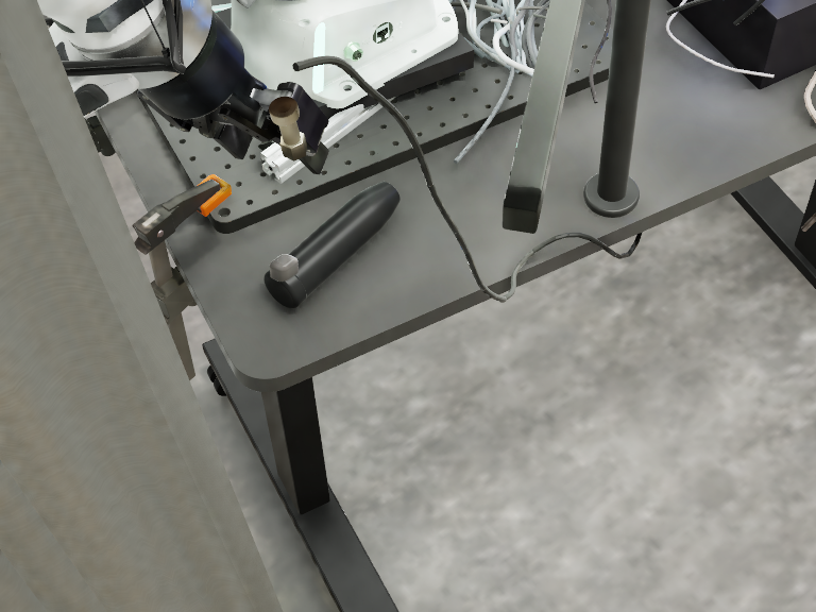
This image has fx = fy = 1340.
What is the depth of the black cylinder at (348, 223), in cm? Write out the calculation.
True span: about 15.2 cm
Edges: (272, 295), (391, 184)
Span in the image = sqrt((391 - 272)^2 + (295 - 184)^2) = 163 px
Distance from the camera = focal length * true span / span in the image = 1340 * 15.2 / 163 = 125.0 cm
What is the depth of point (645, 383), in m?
2.151
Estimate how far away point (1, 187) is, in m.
0.537
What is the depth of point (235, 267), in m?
1.206
